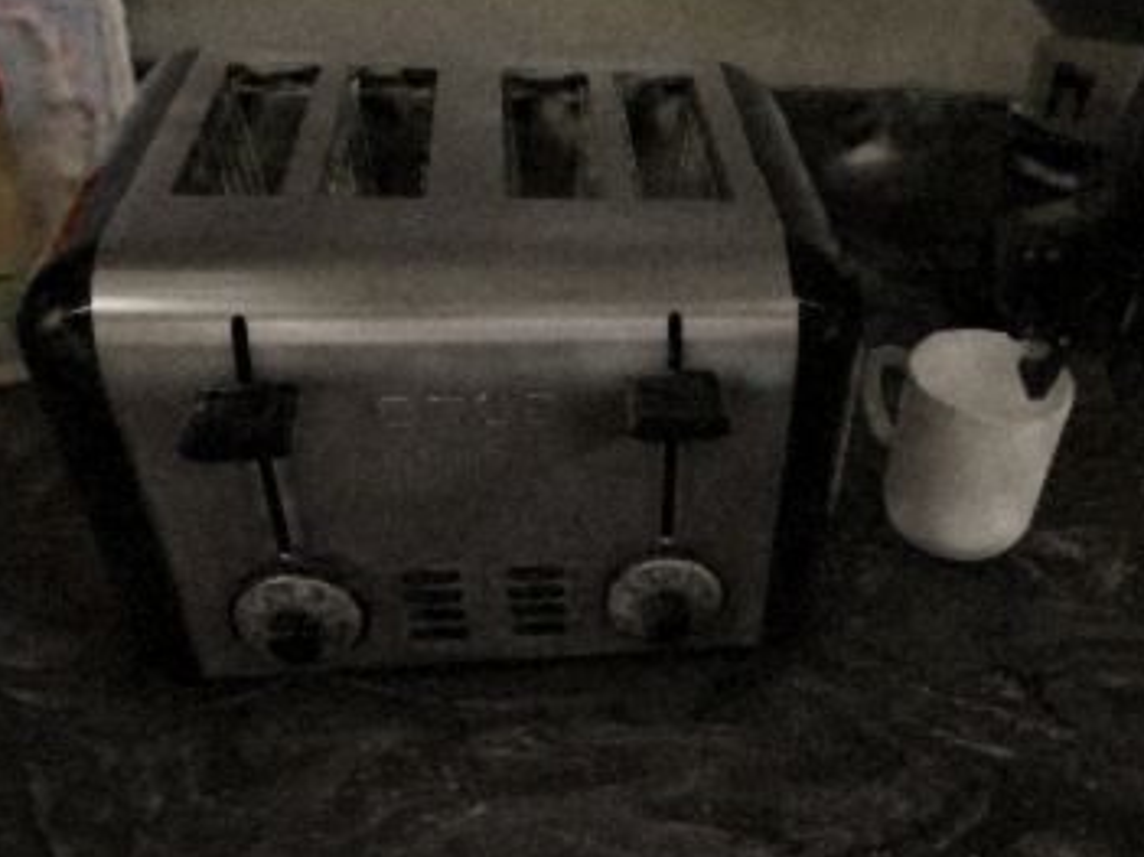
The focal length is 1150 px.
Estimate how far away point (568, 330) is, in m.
0.384
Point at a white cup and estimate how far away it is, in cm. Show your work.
Location: (953, 382)
Edge pixels: (955, 329), (1001, 550)
Size in the image = √((1001 − 955)² + (550 − 329)²) = 226 px
Real size ≈ 11.1 cm
Depth = focal length × real size ÷ size in the image = 1150 × 11.1 ÷ 226 = 56.5 cm
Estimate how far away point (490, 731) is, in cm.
46.5
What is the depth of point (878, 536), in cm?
57.7
